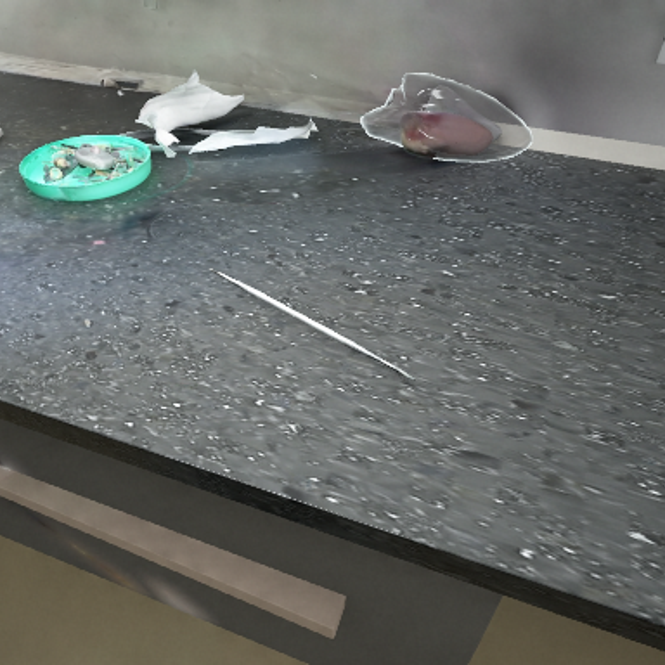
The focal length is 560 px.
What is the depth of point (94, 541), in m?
0.437
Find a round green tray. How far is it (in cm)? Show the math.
Location: (132, 177)
Endpoints: (19, 167), (150, 167)
Apparent size = 150 - 19 = 131 px
True size ≈ 11.7 cm
Distance = focal length × true size / apparent size = 560 × 11.7 / 131 = 50.0 cm
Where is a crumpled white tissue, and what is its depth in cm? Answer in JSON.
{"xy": [189, 101], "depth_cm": 58.2}
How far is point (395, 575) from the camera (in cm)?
30.4
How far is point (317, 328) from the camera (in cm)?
35.4
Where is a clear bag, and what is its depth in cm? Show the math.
Location: (439, 118)
Endpoints: (387, 99), (520, 152)
Apparent size = √((520 - 387)² + (152 - 99)²) = 143 px
True size ≈ 14.4 cm
Distance = focal length × true size / apparent size = 560 × 14.4 / 143 = 56.4 cm
